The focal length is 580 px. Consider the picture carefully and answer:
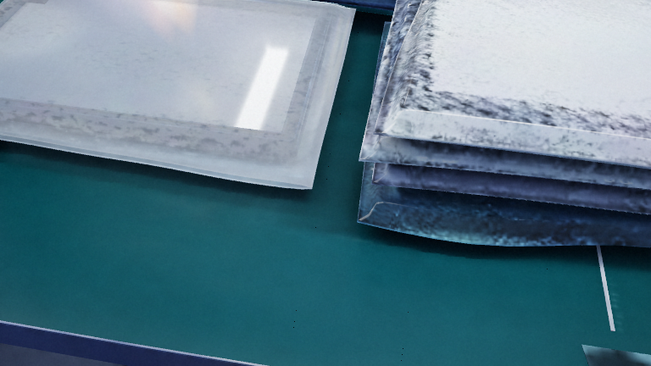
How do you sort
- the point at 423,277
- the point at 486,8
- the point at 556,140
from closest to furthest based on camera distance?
the point at 556,140 < the point at 423,277 < the point at 486,8

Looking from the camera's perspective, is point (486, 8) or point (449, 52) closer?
point (449, 52)

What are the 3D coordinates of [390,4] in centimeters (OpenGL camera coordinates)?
(5.2, 14.2, -46.5)

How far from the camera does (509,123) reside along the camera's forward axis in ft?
0.90

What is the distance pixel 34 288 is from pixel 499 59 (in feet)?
0.87

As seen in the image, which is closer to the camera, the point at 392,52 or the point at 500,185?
the point at 500,185

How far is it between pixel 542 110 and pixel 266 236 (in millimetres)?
155

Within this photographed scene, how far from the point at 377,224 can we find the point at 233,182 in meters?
0.09

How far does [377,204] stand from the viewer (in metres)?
0.31

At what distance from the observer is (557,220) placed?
0.31 metres

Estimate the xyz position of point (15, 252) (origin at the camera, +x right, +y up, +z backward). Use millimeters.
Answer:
(-161, -36, -302)

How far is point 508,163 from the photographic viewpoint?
11.41 inches

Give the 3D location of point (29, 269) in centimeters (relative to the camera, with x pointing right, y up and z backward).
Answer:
(-15.0, -4.4, -29.5)

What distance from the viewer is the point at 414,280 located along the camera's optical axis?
300 mm

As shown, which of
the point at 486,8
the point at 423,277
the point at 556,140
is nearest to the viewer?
the point at 556,140

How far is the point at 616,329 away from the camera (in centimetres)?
28.4

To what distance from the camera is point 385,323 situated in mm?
282

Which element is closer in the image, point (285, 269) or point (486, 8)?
point (285, 269)

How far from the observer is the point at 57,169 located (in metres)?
0.34

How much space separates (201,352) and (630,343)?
20.3cm

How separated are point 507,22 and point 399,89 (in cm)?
9.5

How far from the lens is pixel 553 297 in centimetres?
29.5

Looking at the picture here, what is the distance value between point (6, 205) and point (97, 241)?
6.2 cm
